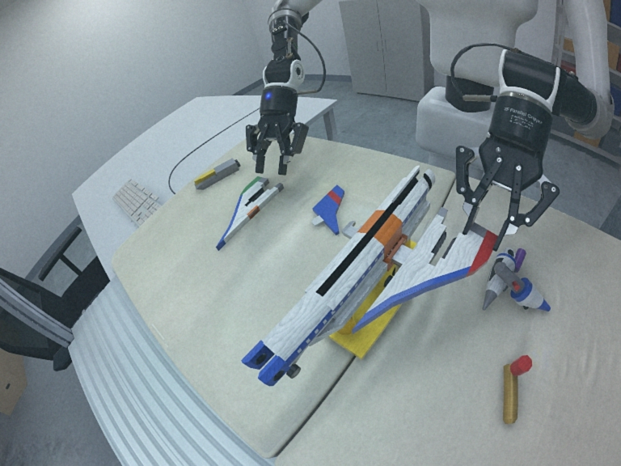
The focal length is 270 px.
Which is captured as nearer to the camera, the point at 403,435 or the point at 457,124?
the point at 403,435

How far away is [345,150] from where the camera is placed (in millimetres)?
647

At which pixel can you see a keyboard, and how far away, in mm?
(133, 202), 930 mm

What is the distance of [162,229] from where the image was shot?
59.6cm

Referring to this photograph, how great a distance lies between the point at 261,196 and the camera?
57.0 centimetres

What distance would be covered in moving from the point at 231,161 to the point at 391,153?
68.46 inches

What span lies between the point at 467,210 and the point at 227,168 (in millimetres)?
565

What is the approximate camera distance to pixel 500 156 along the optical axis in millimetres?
247

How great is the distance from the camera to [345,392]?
30.3 cm

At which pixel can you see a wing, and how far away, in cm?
(246, 201), 56.8 cm

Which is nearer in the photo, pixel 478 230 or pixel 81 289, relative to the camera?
pixel 478 230

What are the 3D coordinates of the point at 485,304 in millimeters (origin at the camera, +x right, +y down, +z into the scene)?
(239, 98, 312)

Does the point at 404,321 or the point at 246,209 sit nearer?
the point at 404,321

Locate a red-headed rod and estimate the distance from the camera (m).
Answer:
[509,388], 0.236 m

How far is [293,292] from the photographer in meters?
0.418

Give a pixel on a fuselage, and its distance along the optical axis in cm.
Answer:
(313, 315), 23.9 cm

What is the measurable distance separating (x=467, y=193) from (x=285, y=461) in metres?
0.397

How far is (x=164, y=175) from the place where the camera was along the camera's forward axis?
1.061m

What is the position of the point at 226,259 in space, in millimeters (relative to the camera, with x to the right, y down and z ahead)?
(-157, 49, 491)

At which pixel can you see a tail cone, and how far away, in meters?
(528, 294), 0.285 meters

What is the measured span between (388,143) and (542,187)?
7.076ft

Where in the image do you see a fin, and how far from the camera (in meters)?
(323, 212), 0.508 meters

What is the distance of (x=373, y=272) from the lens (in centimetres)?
28.9
